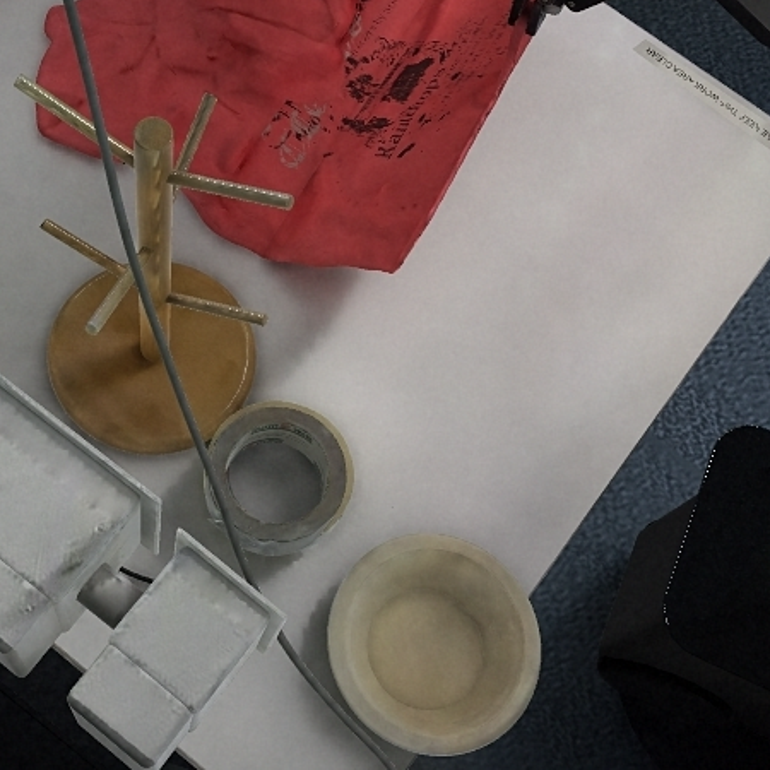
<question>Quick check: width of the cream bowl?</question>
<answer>15.8 cm</answer>
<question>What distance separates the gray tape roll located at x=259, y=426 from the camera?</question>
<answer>97.0 cm</answer>
